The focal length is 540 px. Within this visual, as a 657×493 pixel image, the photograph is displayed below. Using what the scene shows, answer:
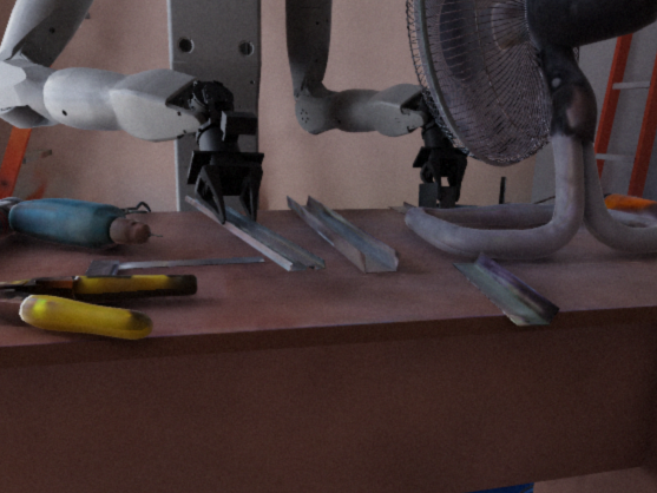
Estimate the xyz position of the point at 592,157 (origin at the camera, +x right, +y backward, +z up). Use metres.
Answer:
(0.372, -0.754, 0.125)

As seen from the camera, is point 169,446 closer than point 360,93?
Yes

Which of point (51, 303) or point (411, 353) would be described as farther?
point (411, 353)

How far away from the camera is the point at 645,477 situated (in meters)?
0.80

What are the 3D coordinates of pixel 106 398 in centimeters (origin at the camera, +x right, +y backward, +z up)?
(-24.6, -59.6, -16.8)

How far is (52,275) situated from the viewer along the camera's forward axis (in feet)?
2.00

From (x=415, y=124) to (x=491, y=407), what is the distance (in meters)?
0.62

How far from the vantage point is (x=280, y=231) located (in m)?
0.86

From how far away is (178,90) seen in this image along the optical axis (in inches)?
32.76

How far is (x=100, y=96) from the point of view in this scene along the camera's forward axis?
87.2 cm

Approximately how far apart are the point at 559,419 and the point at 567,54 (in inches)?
20.36

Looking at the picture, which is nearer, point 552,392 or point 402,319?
point 402,319

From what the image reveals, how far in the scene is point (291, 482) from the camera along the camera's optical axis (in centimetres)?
67.6

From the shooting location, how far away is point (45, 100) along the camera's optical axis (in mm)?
925

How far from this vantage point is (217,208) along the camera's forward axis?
743mm

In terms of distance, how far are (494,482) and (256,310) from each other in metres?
0.47

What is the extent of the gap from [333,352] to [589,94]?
495 mm
